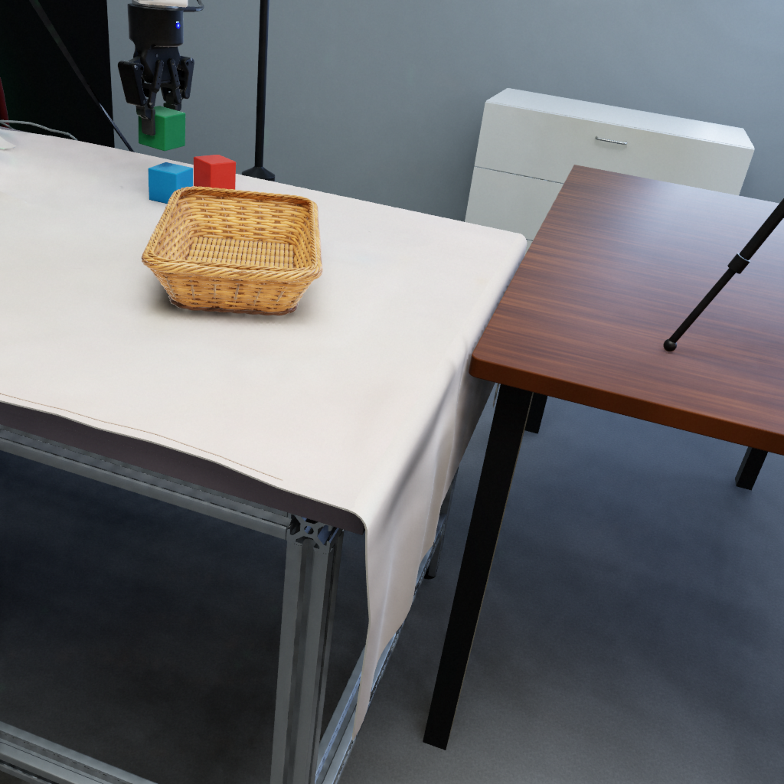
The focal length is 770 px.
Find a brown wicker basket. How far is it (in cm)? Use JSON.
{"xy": [220, 259], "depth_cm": 99.5}
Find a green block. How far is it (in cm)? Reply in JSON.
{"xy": [171, 129], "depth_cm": 114.9}
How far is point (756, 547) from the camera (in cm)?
185.6
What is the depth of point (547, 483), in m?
1.98
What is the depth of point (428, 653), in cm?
145.1
